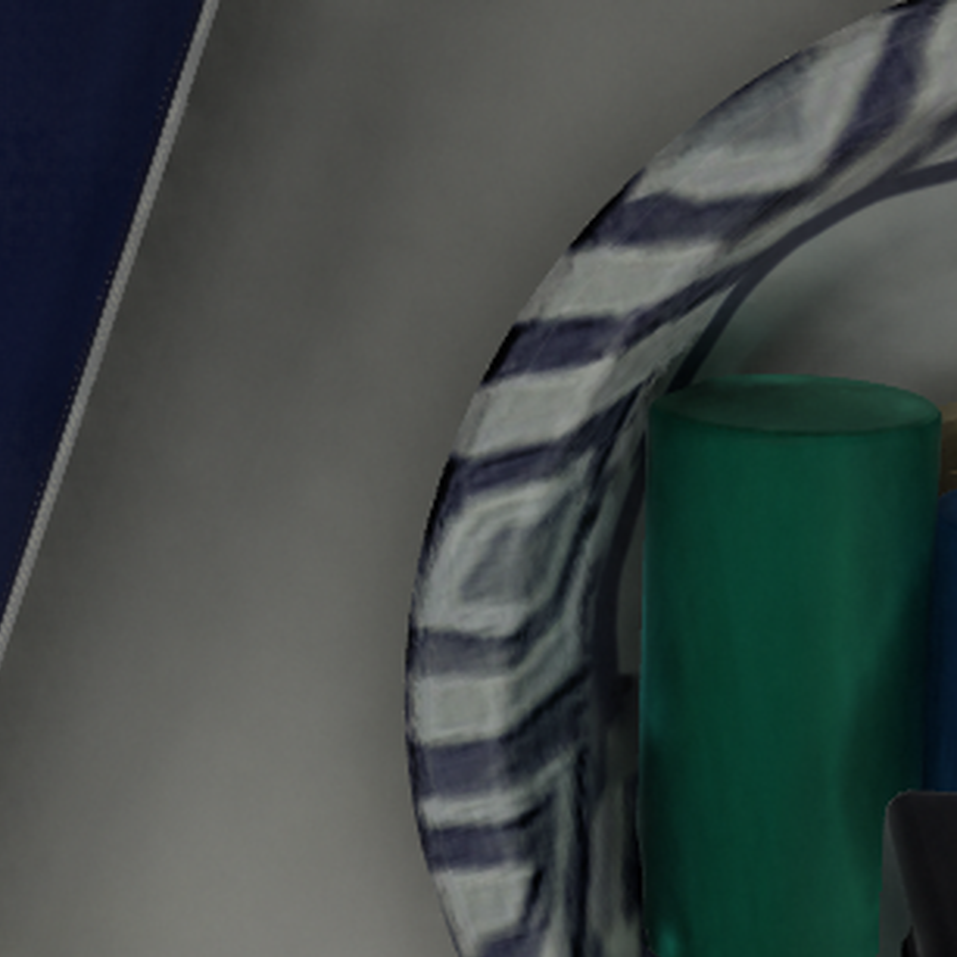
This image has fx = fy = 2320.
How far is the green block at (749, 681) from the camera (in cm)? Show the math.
Actual size ~ 3.0 cm
Opposite edges: (642, 678), (928, 686)
Apparent size = sqrt((928 - 642)**2 + (686 - 678)**2) = 286 px
Distance from the camera = focal length * actual size / apparent size = 2320 * 3.0 / 286 = 24.3 cm
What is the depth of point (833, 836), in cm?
23.9
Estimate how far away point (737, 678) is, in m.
0.234
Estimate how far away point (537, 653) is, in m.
0.237
